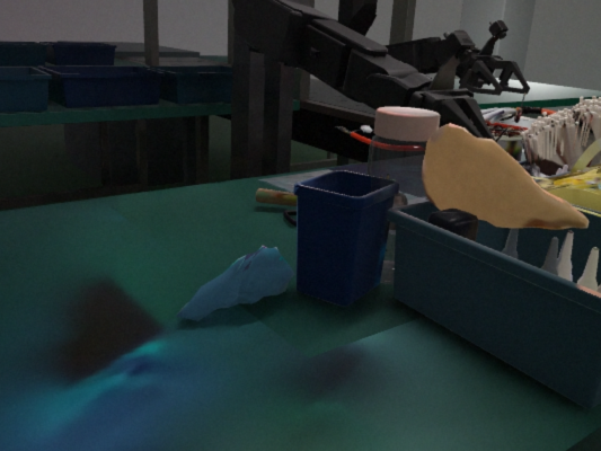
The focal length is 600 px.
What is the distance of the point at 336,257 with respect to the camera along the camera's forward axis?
1.825 feet

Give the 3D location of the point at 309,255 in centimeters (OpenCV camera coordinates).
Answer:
(0.9, 2.9, 57.3)

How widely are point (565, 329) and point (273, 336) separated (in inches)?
9.11

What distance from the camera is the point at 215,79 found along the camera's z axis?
5.885 ft

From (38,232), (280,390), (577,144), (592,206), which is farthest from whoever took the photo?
(577,144)

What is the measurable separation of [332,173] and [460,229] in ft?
0.494

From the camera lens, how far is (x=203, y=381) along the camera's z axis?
44.7 cm

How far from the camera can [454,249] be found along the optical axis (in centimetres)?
50.5

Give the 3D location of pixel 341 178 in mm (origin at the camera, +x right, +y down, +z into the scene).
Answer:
(42, -49, 625)

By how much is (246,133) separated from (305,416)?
1135mm

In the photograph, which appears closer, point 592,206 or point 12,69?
point 592,206

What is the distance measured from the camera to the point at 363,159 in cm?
177.9

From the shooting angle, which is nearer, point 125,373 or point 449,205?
point 125,373

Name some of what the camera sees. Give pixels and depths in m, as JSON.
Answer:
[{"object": "pale blue crumpled cloth", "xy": [266, 262], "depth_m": 0.538}, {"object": "parts crate", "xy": [70, 83], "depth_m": 1.559}, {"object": "dark blue bin", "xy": [345, 221], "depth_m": 0.540}]

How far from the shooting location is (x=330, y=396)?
0.438 m

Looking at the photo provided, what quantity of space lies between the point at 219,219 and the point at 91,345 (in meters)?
0.336

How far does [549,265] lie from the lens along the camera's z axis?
50.3 centimetres

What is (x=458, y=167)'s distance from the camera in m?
0.539
